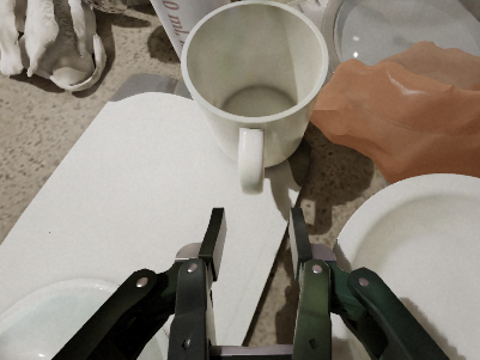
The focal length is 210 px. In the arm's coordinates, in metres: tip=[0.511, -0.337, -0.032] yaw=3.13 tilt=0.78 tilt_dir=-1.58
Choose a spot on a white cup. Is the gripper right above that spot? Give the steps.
White cup: pixel (268, 96)
Spot straight below the gripper: (260, 220)
Gap right in the image: about 0.009 m
Gap up in the image: about 0.129 m
Image right, in the arm's axes = (cos(yaw), sin(yaw)) = (cos(3.13), sin(3.13)) = (-1.000, 0.012)
Image up, in the arm's axes = (-sin(yaw), cos(yaw)) = (-0.012, -1.000)
Move = gap right * image right + gap up * image up = 0.009 * (-1.000, 0.012) + 0.129 * (-0.012, -1.000) = (-0.011, -0.129) m
Goal = tip + move = (0.511, -0.337) + (-0.011, -0.129) = (0.500, -0.466) m
Length of the move = sqrt((-0.011)^2 + (-0.129)^2) = 0.129 m
Lined up (within 0.02 m)? 0.129 >= 0.02, so no
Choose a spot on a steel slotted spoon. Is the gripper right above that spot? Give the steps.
Steel slotted spoon: pixel (119, 7)
Spot straight below the gripper: (260, 220)
Gap right in the image: about -0.176 m
Gap up in the image: about 0.256 m
Image right, in the arm's axes = (cos(yaw), sin(yaw)) = (cos(3.13), sin(3.13)) = (-1.000, 0.012)
Image up, in the arm's axes = (-sin(yaw), cos(yaw)) = (-0.012, -1.000)
Move = gap right * image right + gap up * image up = -0.176 * (-1.000, 0.012) + 0.256 * (-0.012, -1.000) = (0.173, -0.258) m
Goal = tip + move = (0.511, -0.337) + (0.173, -0.258) = (0.684, -0.595) m
Length of the move = sqrt(0.173^2 + (-0.258)^2) = 0.311 m
Lined up (within 0.02 m)? 0.311 >= 0.02, so no
